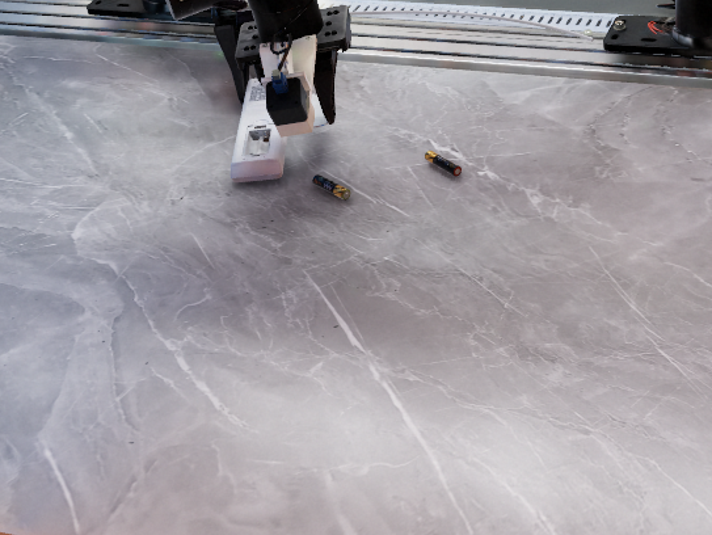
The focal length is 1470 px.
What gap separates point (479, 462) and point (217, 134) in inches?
22.29

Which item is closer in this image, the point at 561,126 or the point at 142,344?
the point at 142,344

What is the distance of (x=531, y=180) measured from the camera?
1.32 meters

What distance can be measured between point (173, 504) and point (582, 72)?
692mm

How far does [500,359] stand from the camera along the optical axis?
110.4 centimetres

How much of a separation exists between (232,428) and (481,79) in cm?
56.2

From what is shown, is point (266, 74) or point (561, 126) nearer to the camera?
point (266, 74)

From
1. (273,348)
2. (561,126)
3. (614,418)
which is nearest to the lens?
(614,418)

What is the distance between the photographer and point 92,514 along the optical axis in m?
1.02

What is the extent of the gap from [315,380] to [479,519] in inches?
7.79

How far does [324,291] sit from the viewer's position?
1.21 metres

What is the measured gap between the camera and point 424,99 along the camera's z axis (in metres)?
1.47

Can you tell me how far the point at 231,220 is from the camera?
131.9cm

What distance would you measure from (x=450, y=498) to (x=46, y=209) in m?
0.56

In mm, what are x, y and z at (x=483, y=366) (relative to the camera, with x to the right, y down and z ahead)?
(95, 74, 1100)

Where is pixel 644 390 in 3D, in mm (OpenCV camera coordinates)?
(208, 88, 1055)

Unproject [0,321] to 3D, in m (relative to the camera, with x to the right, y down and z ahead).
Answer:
(-0.294, 0.045, 1.229)

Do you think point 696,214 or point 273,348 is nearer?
point 273,348

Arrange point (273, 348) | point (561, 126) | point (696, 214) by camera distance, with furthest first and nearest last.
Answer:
point (561, 126)
point (696, 214)
point (273, 348)

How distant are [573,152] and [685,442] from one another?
0.41 meters

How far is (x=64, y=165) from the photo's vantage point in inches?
56.83

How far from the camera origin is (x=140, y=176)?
4.619 ft

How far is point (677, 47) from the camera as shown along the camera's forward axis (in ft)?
4.74
